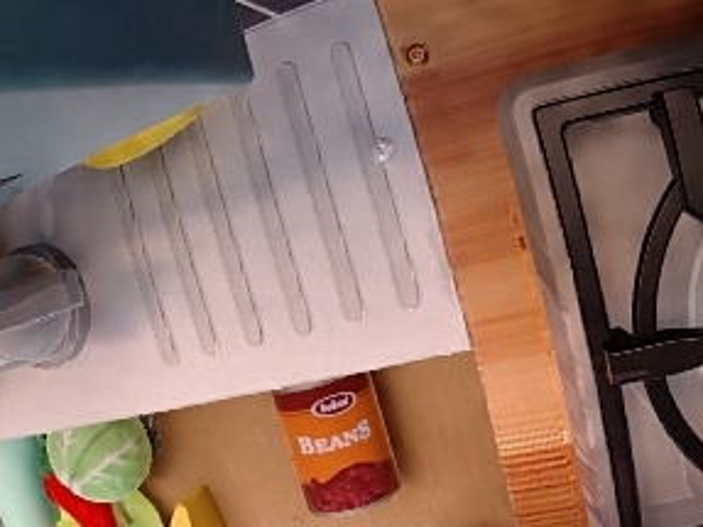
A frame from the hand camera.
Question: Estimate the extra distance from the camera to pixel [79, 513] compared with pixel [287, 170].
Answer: It's 5.5 inches deeper.

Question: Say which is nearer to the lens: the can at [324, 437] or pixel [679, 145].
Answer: It's pixel [679, 145].

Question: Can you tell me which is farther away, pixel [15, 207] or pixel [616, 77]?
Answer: The more distant is pixel [15, 207].

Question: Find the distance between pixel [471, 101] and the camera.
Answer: Pixel [471, 101] sits about 7.1 inches away.

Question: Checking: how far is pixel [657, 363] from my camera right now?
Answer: It's 5.7 inches away.

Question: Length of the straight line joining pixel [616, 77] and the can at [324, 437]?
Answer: Around 7.0 inches, point to point.

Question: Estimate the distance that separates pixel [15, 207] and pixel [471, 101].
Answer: About 7.1 inches apart.

